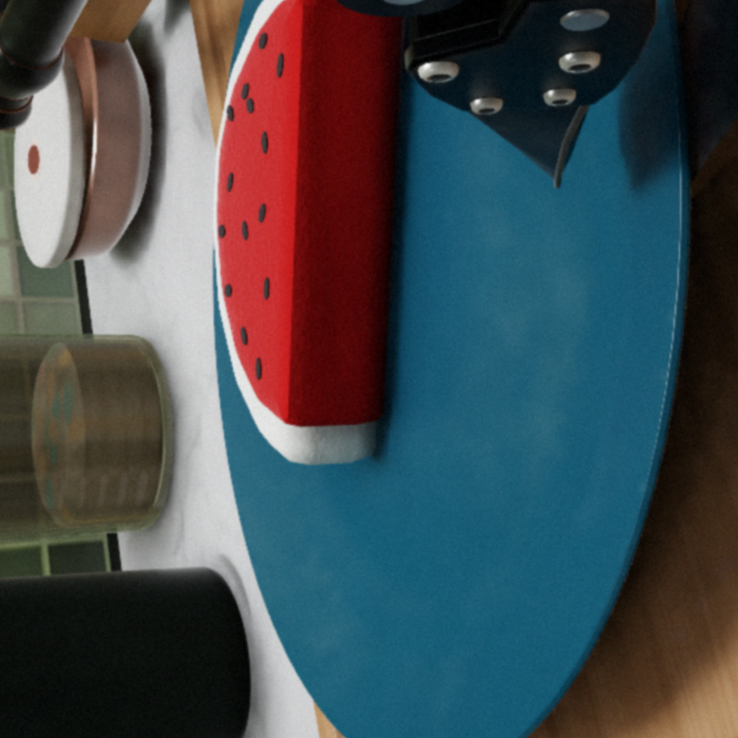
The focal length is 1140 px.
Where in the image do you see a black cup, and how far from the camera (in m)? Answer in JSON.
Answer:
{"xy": [89, 660], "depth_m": 0.425}

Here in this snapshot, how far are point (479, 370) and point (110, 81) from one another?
326mm

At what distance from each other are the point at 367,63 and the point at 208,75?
176 millimetres

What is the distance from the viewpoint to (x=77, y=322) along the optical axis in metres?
0.65

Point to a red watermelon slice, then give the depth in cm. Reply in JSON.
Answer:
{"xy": [335, 108], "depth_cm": 28.9}

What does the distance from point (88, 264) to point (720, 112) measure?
535 mm

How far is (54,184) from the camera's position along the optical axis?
21.36 inches

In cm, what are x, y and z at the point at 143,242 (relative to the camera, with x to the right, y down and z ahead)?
(-11.0, -6.2, 56.7)

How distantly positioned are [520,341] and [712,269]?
0.04m

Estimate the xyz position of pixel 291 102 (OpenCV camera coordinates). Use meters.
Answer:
(-0.019, -0.066, 0.287)

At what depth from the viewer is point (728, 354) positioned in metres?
0.22

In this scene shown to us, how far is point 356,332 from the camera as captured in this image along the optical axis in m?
0.30

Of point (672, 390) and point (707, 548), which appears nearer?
point (672, 390)

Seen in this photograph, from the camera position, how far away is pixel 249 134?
0.32 m

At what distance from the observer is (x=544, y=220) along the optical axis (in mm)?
239

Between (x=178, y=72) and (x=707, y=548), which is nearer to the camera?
(x=707, y=548)

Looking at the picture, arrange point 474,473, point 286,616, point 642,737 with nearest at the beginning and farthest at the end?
point 642,737, point 474,473, point 286,616

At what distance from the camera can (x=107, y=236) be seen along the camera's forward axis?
0.56 metres

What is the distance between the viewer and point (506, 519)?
25.3 centimetres
